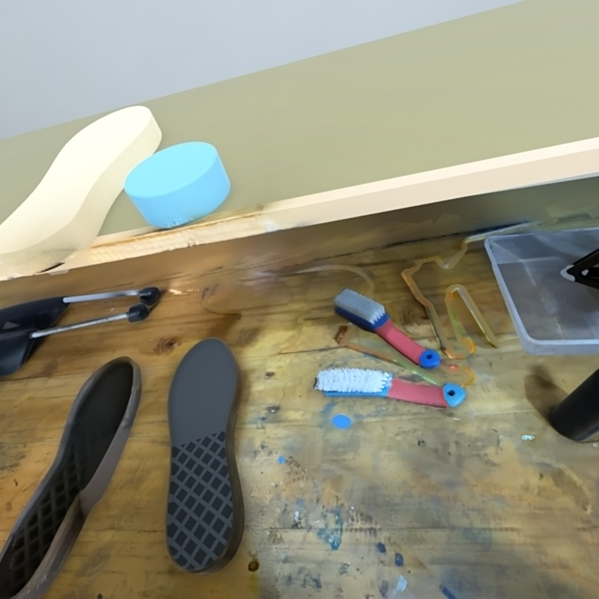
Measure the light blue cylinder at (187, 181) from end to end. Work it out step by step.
Physical size: about 7.1 cm
Endpoints: (134, 204), (223, 167)
Apparent size = sqrt((223 - 134)^2 + (204 - 167)^2) = 96 px
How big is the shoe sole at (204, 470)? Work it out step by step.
Physical size: about 27.8 cm
Endpoints: (204, 338), (204, 574)
Apparent size = 574 - 338 = 236 px
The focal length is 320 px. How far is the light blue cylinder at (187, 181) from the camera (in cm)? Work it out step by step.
Depth = focal length * physical size / apparent size = 320 * 7.1 / 96 = 23.7 cm
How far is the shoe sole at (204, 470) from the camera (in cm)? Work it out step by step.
Depth = focal length * physical size / apparent size = 320 * 27.8 / 236 = 37.7 cm
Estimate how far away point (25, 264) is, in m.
0.243
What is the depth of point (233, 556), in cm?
32.7
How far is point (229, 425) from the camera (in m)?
0.397
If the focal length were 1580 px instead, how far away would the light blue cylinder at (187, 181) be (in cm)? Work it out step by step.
Depth = focal length * physical size / apparent size = 1580 * 7.1 / 96 = 116.9 cm
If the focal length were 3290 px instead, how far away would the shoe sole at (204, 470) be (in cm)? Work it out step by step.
Depth = focal length * physical size / apparent size = 3290 * 27.8 / 236 = 387.6 cm
